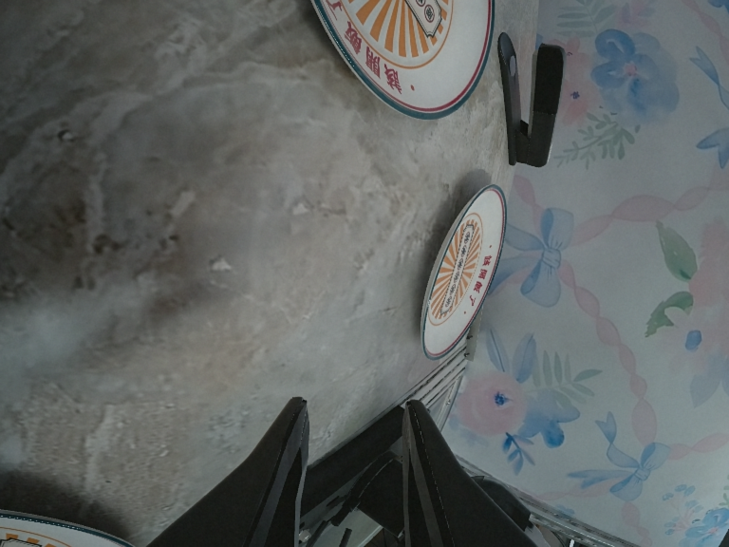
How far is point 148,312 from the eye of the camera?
0.099m

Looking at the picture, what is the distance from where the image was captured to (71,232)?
0.227ft

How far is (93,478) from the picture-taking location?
89 millimetres

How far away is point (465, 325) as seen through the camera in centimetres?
36.0

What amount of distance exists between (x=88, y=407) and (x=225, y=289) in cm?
7.6

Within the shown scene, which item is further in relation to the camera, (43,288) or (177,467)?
(177,467)

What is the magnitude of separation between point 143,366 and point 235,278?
0.052 meters

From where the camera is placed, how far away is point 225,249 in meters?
0.117

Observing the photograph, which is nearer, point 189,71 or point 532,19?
point 189,71

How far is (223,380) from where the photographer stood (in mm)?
137

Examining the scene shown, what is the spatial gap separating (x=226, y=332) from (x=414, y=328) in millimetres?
190

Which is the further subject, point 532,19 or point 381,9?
point 532,19

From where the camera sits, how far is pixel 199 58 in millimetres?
80

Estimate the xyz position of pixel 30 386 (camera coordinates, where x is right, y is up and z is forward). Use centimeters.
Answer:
(-11.4, -3.8, 6.5)

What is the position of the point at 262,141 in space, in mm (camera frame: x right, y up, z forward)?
(-39, 50, 112)

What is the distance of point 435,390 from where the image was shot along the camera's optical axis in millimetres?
435

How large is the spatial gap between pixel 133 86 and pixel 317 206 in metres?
0.095
